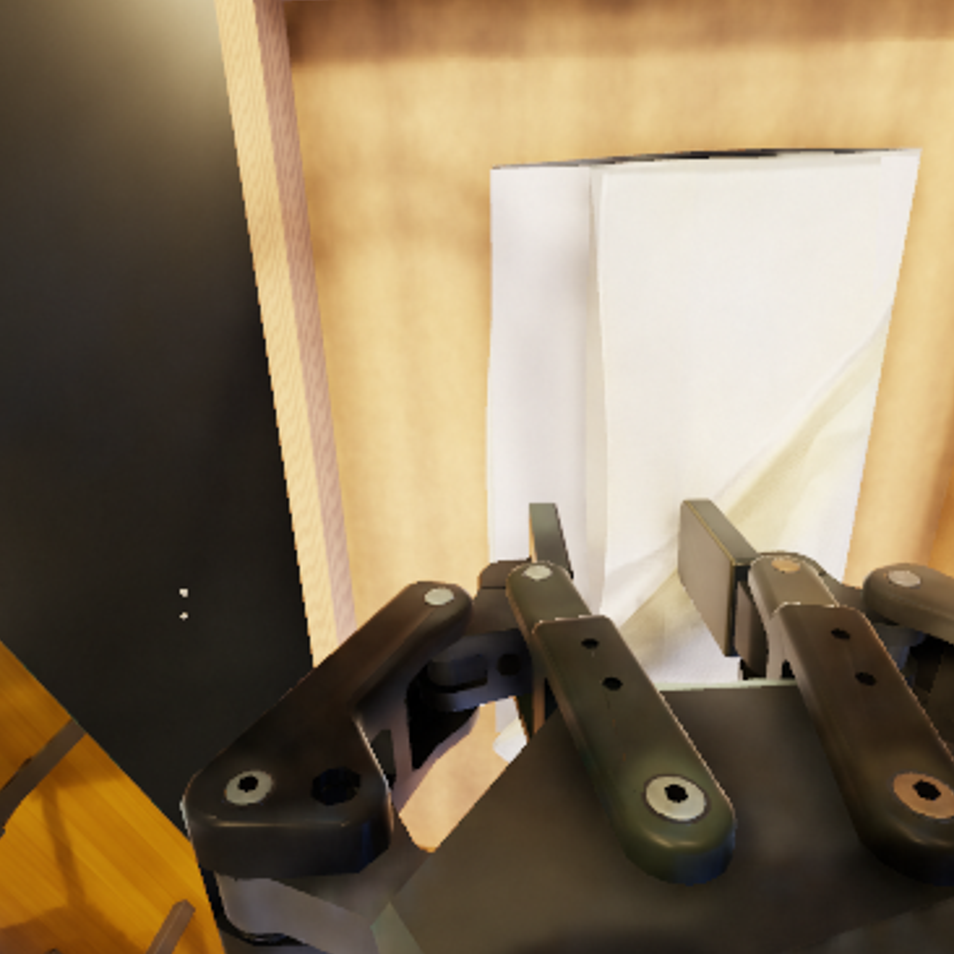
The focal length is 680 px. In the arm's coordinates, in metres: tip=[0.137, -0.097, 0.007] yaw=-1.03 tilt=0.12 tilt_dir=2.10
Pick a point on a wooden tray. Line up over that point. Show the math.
Wooden tray: at (418, 243)
Where the gripper would land: (614, 517)
Offset right in the picture ≈ -0.050 m
Offset up in the picture ≈ 0.068 m
Picture right, in the arm's axes = (cos(yaw), sin(yaw)) = (cos(-1.03), sin(-1.03)) = (0.515, -0.857)
Picture up, in the arm's axes = (-sin(yaw), cos(yaw)) = (0.857, 0.515)
Move = offset right × picture right + offset up × picture up = -0.050 × (0.515, -0.857) + 0.068 × (0.857, 0.515) = (0.033, 0.078) m
Target = tip + move = (0.137, -0.097) + (0.033, 0.078) = (0.170, -0.019) m
Length of the move = √(0.033² + 0.078²) = 0.085 m
Lined up to begin with (within 0.02 m)? 0.085 ≥ 0.02, so no
